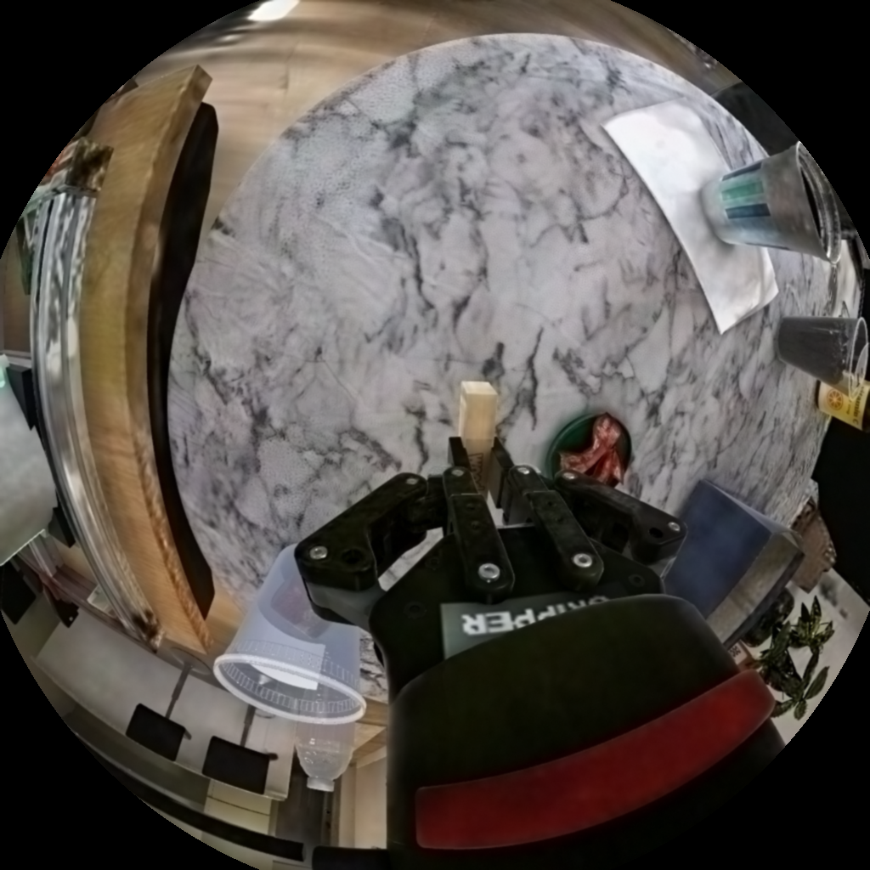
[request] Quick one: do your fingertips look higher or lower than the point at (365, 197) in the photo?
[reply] The fingertips are lower in the photo.
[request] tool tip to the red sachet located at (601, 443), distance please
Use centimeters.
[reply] About 13 centimeters from the red sachet located at (601, 443).
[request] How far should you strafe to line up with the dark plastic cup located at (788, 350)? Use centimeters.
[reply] 41 centimeters right.
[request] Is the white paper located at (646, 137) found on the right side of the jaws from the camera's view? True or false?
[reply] True.
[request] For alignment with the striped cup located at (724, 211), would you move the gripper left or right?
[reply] Right, I think.
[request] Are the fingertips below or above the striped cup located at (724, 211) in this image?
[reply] In the image, the fingertips are below the striped cup located at (724, 211).
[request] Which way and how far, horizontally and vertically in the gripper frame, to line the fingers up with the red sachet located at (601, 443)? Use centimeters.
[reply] The alignment correction needed for the red sachet located at (601, 443) in gripper coordinates is 12 centimeters right and 2 centimeters down.
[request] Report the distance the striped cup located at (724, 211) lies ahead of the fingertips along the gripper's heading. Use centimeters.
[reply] That'd be 4 centimeters.
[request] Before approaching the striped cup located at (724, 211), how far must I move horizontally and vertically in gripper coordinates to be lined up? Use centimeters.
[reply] To center the striped cup located at (724, 211) on the tool axis, the gripper moves 23 centimeters right and 20 centimeters up.
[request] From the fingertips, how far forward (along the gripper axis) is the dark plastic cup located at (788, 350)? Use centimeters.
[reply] Close to 5 centimeters.
